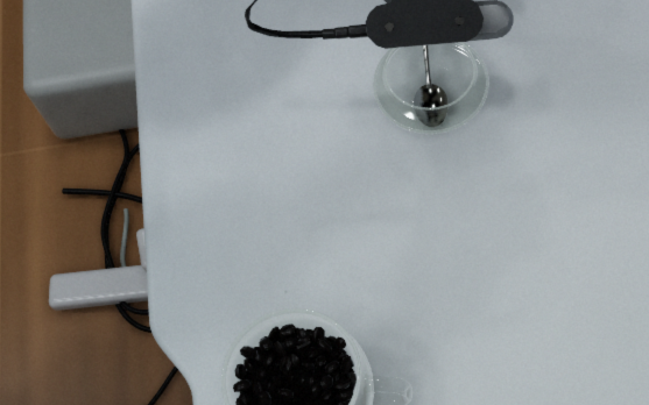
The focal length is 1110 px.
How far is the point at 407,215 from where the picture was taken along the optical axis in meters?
0.818

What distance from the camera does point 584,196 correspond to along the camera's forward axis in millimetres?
808

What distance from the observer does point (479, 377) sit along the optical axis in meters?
0.759

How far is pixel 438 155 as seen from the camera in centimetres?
83.7

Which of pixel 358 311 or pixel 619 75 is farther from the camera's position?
pixel 619 75

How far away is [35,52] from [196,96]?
2.754 ft

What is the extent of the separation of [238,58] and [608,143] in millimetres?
301

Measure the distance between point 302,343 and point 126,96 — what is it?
1.015 metres

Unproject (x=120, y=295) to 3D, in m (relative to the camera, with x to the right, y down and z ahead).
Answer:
(-0.289, 0.132, 1.613)

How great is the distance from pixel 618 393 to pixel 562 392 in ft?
0.124

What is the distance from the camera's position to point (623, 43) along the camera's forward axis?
86.0 centimetres

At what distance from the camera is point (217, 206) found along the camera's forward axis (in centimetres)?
84.0

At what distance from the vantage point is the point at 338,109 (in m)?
0.864

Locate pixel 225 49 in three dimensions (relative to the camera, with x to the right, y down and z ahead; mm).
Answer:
(-79, -123, 901)

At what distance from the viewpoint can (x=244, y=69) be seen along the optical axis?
2.921 ft

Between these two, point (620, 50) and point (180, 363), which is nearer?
point (180, 363)
